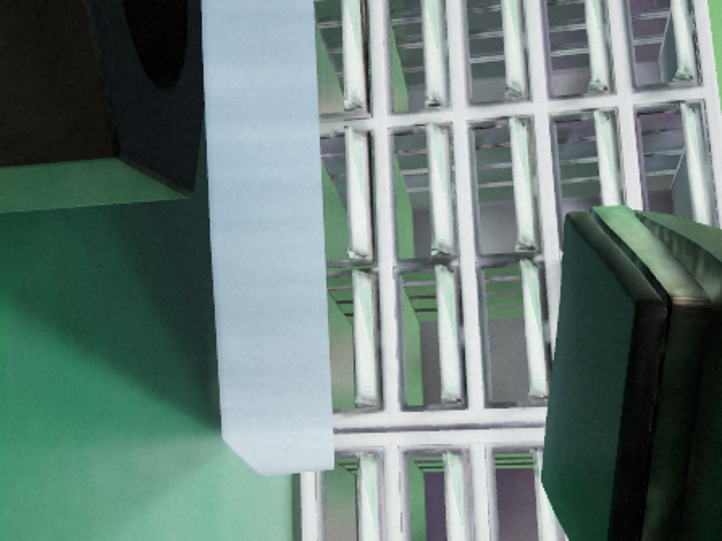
> What's the remaining forward stroke to the point at [298, 388]? Reply in plain English.
I'd say 2.3 centimetres.
> Vertical offset of the point at [298, 388] w.r.t. gripper axis, gripper frame. Reply in plain English.
Around 1.4 centimetres down, I think.
> How far forward is the point at [75, 42], measured from the fingertips along where the gripper points? Reply in plain English.
Close to 9.7 centimetres.
> Find how much the point at [75, 42] is above or below the end effector axis, per the wrist camera. Reply in plain English.
About 1.6 centimetres up.
